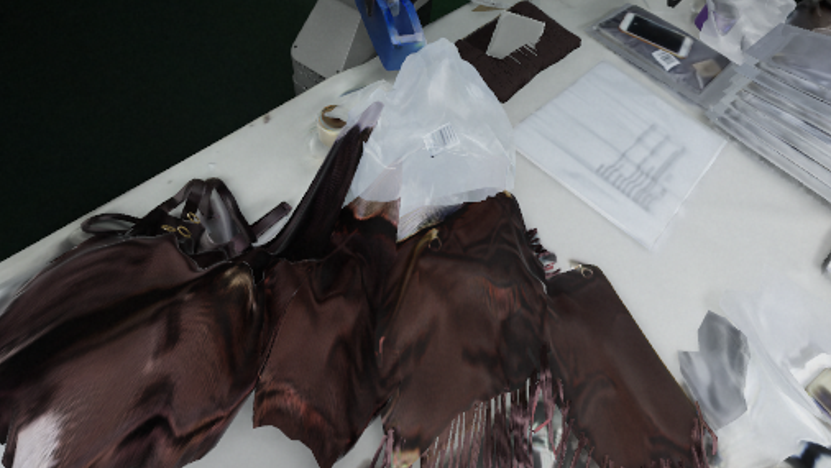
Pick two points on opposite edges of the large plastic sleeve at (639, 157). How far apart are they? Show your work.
True span: about 31.1 cm
Opposite edges: (553, 97), (687, 191)
Span in the image = sqrt((687 - 553)^2 + (191 - 97)^2) = 164 px
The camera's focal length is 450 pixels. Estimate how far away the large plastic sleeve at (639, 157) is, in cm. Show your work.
Distance = focal length * true span / span in the image = 450 * 31.1 / 164 = 85.3 cm
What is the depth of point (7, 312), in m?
0.492
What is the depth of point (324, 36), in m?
1.498
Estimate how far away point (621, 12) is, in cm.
106.4
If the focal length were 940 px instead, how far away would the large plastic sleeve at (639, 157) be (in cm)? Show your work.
Distance = focal length * true span / span in the image = 940 * 31.1 / 164 = 178.3 cm
